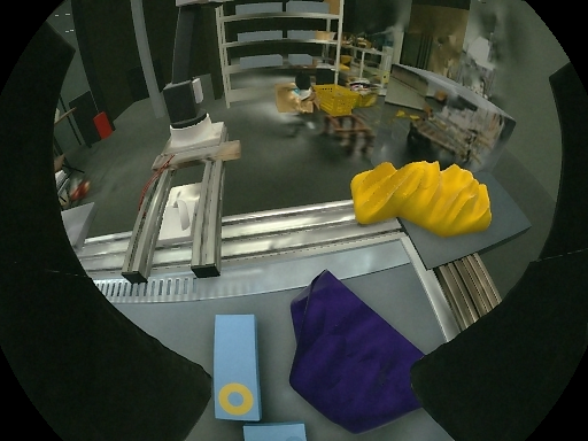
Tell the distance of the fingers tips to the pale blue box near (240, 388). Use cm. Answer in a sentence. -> Right now, the pale blue box near (240, 388) is 13.8cm from the gripper tips.
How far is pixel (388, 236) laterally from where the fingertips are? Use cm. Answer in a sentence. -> Relative to the jaws, the side-to-side position of pixel (388, 236) is 12.9cm right.
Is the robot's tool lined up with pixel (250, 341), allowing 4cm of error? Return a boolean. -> False
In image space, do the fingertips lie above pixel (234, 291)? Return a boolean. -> False.
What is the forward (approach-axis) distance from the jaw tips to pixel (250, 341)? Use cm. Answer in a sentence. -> Along the gripper's pointing direction, pixel (250, 341) lies ahead of the fingertips by 12.3cm.
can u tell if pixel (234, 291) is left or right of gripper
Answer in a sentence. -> With the gripper as reference, pixel (234, 291) sits to the left.
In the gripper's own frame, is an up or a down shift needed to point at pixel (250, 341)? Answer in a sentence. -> In the tool frame, the vertical direction toward pixel (250, 341) is down.
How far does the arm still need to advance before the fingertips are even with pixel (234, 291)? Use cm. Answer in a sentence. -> The forward offset of pixel (234, 291) from the gripper's fingertips along the tool axis is 16.5cm.
